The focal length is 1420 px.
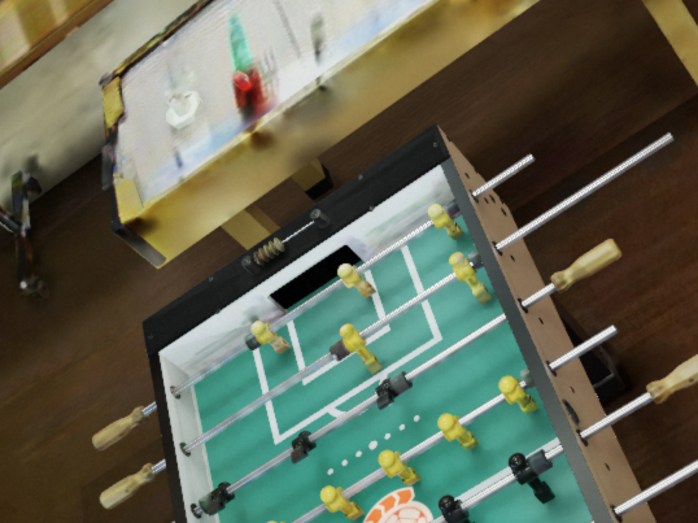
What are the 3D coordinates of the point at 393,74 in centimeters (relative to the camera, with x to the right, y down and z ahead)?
(10.1, -42.1, 319.6)

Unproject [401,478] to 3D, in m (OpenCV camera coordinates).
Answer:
(0.089, 0.368, 2.416)

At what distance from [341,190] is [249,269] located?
0.782ft

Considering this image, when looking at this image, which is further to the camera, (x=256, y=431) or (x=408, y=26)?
(x=408, y=26)

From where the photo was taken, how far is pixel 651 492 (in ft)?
6.79

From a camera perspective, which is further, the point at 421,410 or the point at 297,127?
the point at 297,127

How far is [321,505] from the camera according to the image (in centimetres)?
241.7

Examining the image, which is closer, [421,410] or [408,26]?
[421,410]

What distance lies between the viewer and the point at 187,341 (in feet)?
9.35

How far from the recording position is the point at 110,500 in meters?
2.73

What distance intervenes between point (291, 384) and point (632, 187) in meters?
1.28

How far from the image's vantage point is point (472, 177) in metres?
2.76

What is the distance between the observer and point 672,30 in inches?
129.16

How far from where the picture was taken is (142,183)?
11.078 feet

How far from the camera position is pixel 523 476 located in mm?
2213

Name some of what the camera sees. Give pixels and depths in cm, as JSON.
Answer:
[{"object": "rod", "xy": [347, 347], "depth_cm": 258.9}, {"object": "foosball stick", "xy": [542, 493], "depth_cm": 223.8}]

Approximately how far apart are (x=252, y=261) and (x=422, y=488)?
614 millimetres

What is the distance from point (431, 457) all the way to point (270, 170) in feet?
3.47
